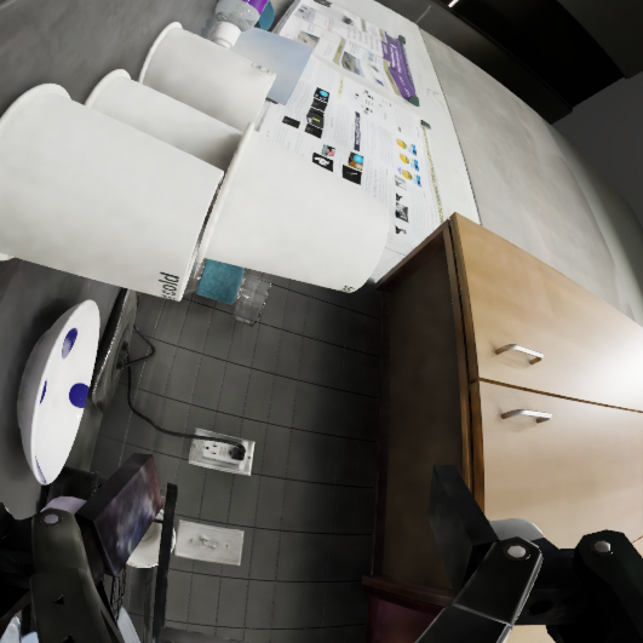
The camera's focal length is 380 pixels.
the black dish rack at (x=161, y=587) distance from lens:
24.4 centimeters
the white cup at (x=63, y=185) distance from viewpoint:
10.0 centimeters
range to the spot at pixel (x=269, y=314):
76.4 centimeters
